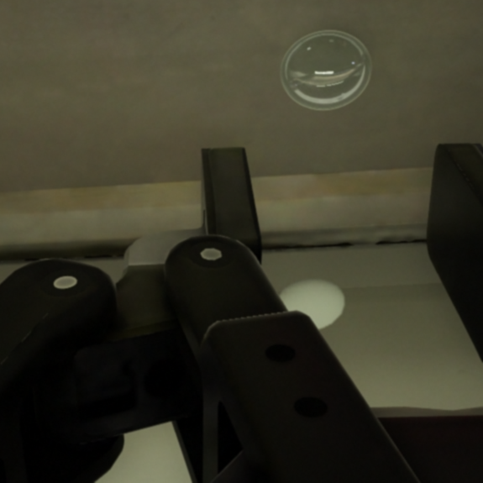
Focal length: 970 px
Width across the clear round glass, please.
roughly 19 mm
